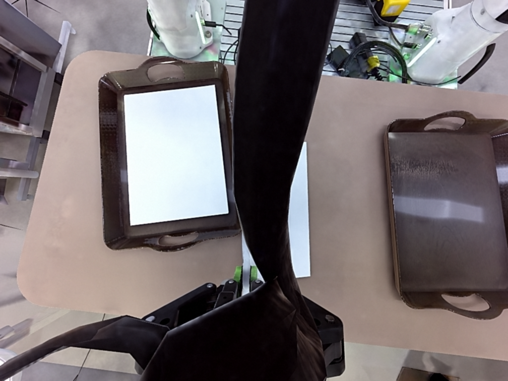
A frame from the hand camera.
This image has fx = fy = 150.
TCP to the brown tray at [111, 193] along tool axis: 130 mm.
the brown tray at [111, 193] L/R of the jaws: Left.
